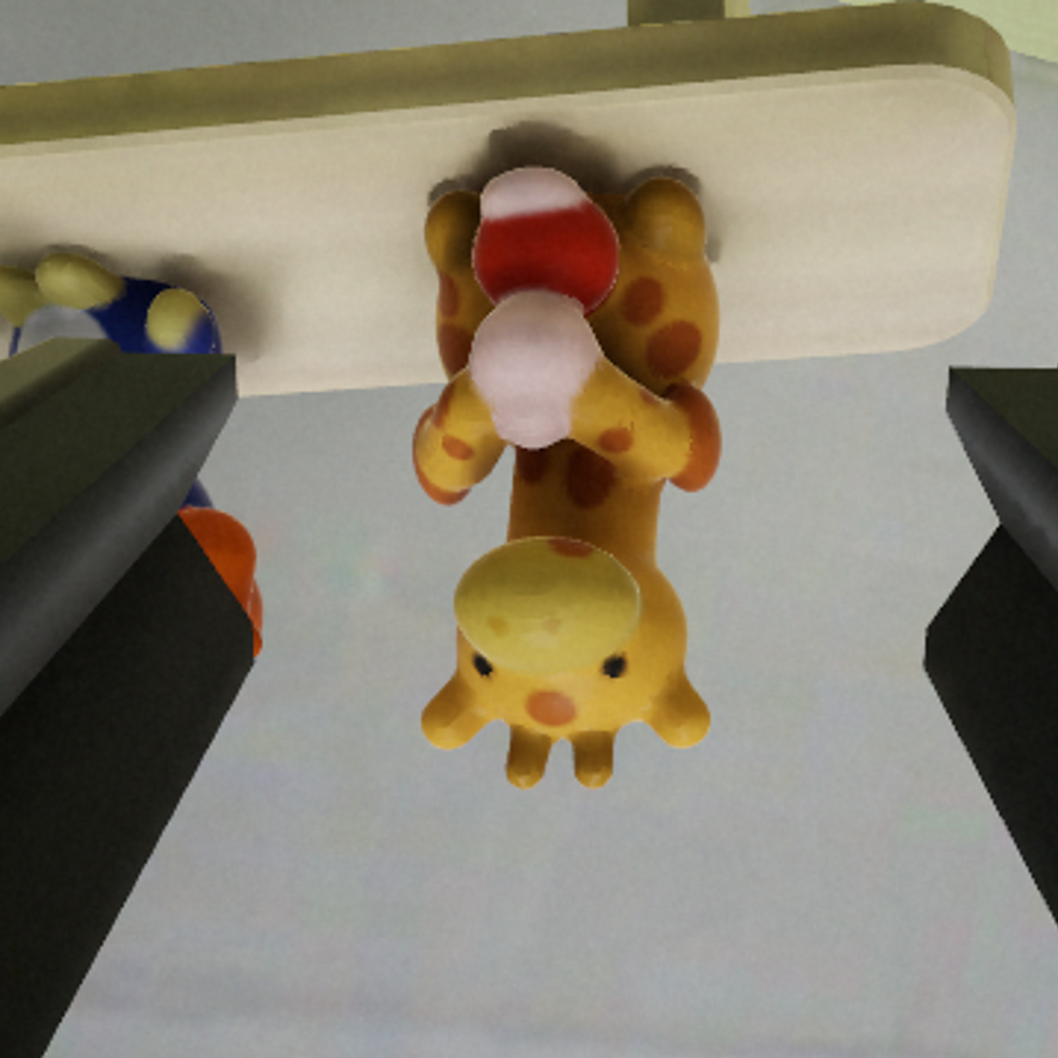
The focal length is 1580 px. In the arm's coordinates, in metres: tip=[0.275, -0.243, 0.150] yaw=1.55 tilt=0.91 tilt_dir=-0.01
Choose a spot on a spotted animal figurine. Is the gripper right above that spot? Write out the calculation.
Spotted animal figurine: pixel (526, 302)
Where the gripper would land: above the picture
Offset right in the picture ≈ -0.006 m
Offset up in the picture ≈ -0.018 m
Picture right, in the arm's axes = (cos(yaw), sin(yaw)) = (cos(1.55), sin(1.55)) = (0.021, 1.000)
Picture up, in the arm's axes = (-sin(yaw), cos(yaw)) = (-1.000, 0.021)
Move = offset right · picture right + offset up · picture up = -0.006 · (0.021, 1.000) + (-0.018) · (-1.000, 0.021) = (0.018, -0.006) m
Goal = tip + move = (0.275, -0.243) + (0.018, -0.006) = (0.293, -0.249) m
Distance to move = √(0.018² + (-0.006)²) = 0.019 m
Lined up (within 0.02 m)? 0.019 < 0.02, so yes
